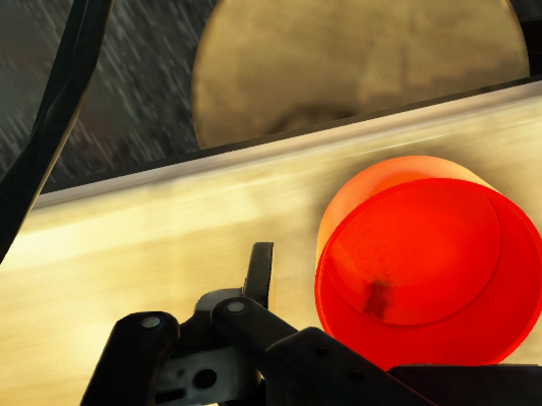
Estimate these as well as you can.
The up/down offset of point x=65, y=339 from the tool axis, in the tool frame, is 0.046 m down.
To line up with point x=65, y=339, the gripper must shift left.
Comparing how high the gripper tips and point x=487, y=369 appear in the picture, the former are higher.
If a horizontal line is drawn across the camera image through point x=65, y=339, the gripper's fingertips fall above it.
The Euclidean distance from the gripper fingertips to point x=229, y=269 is 0.067 m.
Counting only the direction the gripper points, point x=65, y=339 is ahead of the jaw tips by 0.015 m.
